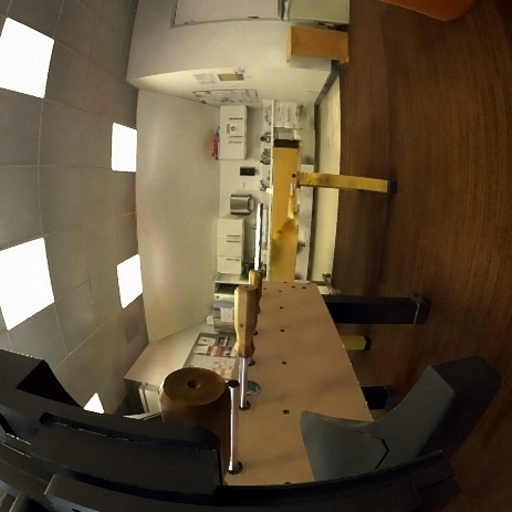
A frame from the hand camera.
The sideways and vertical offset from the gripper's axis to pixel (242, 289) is 0.5 centimeters to the right and 3.4 centimeters down.
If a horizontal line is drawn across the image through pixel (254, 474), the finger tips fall above it.
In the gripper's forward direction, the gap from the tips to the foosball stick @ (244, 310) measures 26.1 centimeters.
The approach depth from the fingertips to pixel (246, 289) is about 27.1 centimeters.
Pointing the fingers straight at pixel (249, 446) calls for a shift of 1.6 centimeters to the right and 28.1 centimeters down.
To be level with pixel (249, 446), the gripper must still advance 16.5 centimeters.
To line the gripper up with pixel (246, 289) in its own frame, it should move 1.0 centimeters to the right and 3.4 centimeters down.
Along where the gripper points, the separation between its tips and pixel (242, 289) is 27.0 centimeters.
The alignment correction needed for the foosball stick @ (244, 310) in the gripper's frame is 0.8 centimeters to the right and 6.5 centimeters down.
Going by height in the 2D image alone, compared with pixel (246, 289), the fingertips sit lower.
